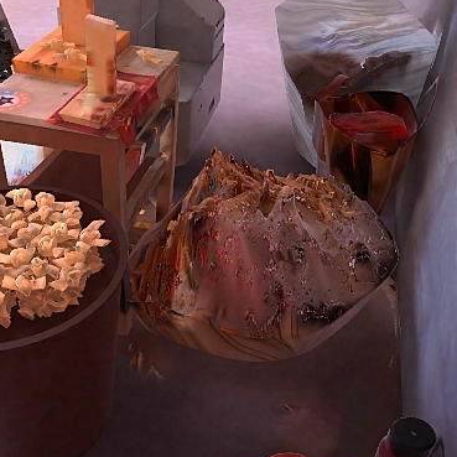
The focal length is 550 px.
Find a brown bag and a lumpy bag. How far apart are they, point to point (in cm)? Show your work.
Brown bag: pixel (388, 164), depth ≈ 125.5 cm
Lumpy bag: pixel (261, 294), depth ≈ 100.0 cm
Difference in the image plane ≈ 42.4 cm
Depth difference = 125.5 − 100.0 = 25.5 cm
Total distance = √(difference in the image plane² + depth difference²) = √(42.4² + 25.5²) = 49.5 cm
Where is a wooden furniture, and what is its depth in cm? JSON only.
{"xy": [13, 104], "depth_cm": 90.4}
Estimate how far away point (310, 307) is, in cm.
100.1
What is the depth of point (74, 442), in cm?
87.8
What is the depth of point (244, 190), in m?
1.08
